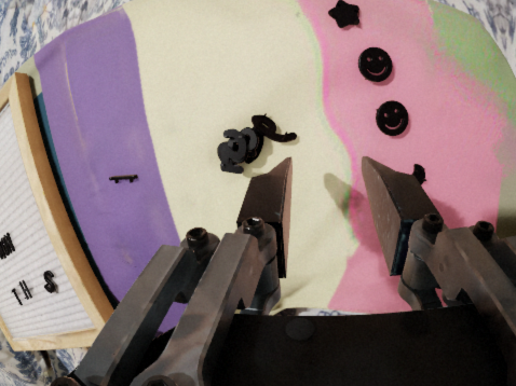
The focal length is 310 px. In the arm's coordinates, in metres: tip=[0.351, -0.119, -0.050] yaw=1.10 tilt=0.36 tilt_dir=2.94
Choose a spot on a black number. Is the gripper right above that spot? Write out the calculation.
Black number: at (270, 132)
Spot straight below the gripper: (328, 159)
Gap right in the picture ≈ -0.027 m
Gap up in the picture ≈ 0.014 m
Picture right, in the arm's axes = (cos(yaw), sin(yaw)) = (cos(1.10), sin(1.10)) = (0.454, 0.891)
Picture up, in the arm's axes = (-sin(yaw), cos(yaw)) = (-0.891, 0.454)
Move = gap right * picture right + gap up * picture up = -0.027 * (0.454, 0.891) + 0.014 * (-0.891, 0.454) = (-0.025, -0.018) m
New position = tip + move = (0.351, -0.119) + (-0.025, -0.018) = (0.326, -0.137) m
Distance to move = sqrt((-0.025)^2 + (-0.018)^2) = 0.031 m
Lined up (within 0.02 m)? 0.031 >= 0.02, so no
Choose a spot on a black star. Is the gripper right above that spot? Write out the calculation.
Black star: at (338, 13)
Spot straight below the gripper: (328, 159)
Gap right in the picture ≈ 0.008 m
Gap up in the picture ≈ 0.077 m
Picture right, in the arm's axes = (cos(yaw), sin(yaw)) = (cos(1.10), sin(1.10)) = (0.454, 0.891)
Picture up, in the arm's axes = (-sin(yaw), cos(yaw)) = (-0.891, 0.454)
Move = gap right * picture right + gap up * picture up = 0.008 * (0.454, 0.891) + 0.077 * (-0.891, 0.454) = (-0.065, 0.042) m
New position = tip + move = (0.351, -0.119) + (-0.065, 0.042) = (0.286, -0.077) m
Distance to move = sqrt((-0.065)^2 + 0.042^2) = 0.077 m
Lined up (within 0.02 m)? 0.077 >= 0.02, so no
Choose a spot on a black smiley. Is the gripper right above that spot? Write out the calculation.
Black smiley: at (384, 60)
Spot straight below the gripper: (328, 159)
Gap right in the picture ≈ 0.031 m
Gap up in the picture ≈ 0.052 m
Picture right, in the arm's axes = (cos(yaw), sin(yaw)) = (cos(1.10), sin(1.10)) = (0.454, 0.891)
Picture up, in the arm's axes = (-sin(yaw), cos(yaw)) = (-0.891, 0.454)
Move = gap right * picture right + gap up * picture up = 0.031 * (0.454, 0.891) + 0.052 * (-0.891, 0.454) = (-0.032, 0.051) m
New position = tip + move = (0.351, -0.119) + (-0.032, 0.051) = (0.319, -0.068) m
Distance to move = sqrt((-0.032)^2 + 0.051^2) = 0.060 m
Lined up (within 0.02 m)? 0.060 >= 0.02, so no
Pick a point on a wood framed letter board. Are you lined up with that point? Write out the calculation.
Wood framed letter board: at (25, 184)
Spot straight below the gripper: (328, 159)
Gap right in the picture ≈ -0.233 m
Gap up in the picture ≈ -0.011 m
Picture right, in the arm's axes = (cos(yaw), sin(yaw)) = (cos(1.10), sin(1.10)) = (0.454, 0.891)
Picture up, in the arm's axes = (-sin(yaw), cos(yaw)) = (-0.891, 0.454)
Move = gap right * picture right + gap up * picture up = -0.233 * (0.454, 0.891) + (-0.011) * (-0.891, 0.454) = (-0.096, -0.213) m
New position = tip + move = (0.351, -0.119) + (-0.096, -0.213) = (0.255, -0.332) m
Distance to move = sqrt((-0.096)^2 + (-0.213)^2) = 0.234 m
Lined up (within 0.02 m)? 0.234 >= 0.02, so no
